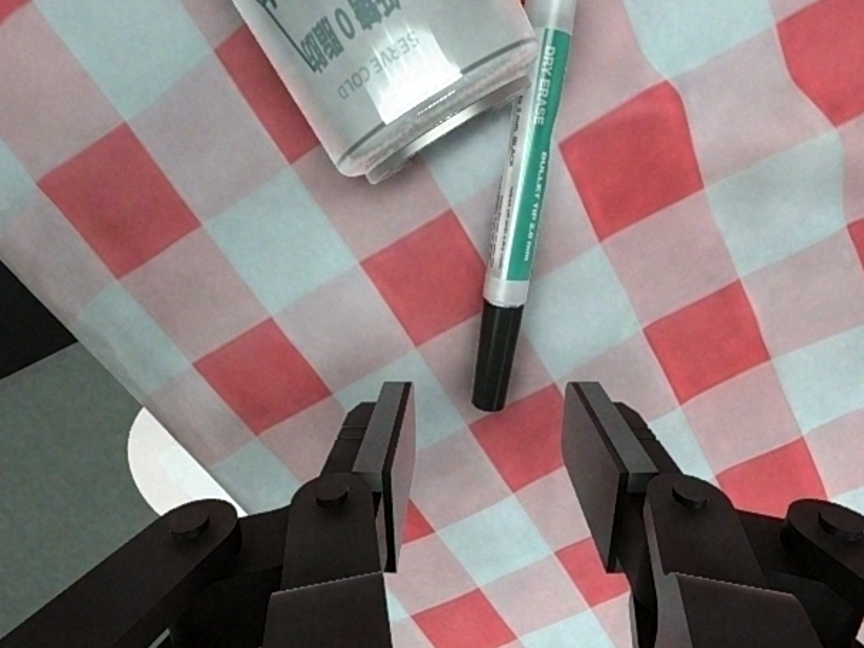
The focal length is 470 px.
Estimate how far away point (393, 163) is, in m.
0.121
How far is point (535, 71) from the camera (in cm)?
14.7
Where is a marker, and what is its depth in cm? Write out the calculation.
Location: (514, 210)
Endpoints: (508, 141), (549, 147)
Apparent span = sqrt((549 - 508)^2 + (147 - 141)^2) = 41 px
Real span ≈ 1.3 cm
Distance = focal length * real span / apparent span = 470 * 1.3 / 41 = 14.9 cm
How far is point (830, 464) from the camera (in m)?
0.214
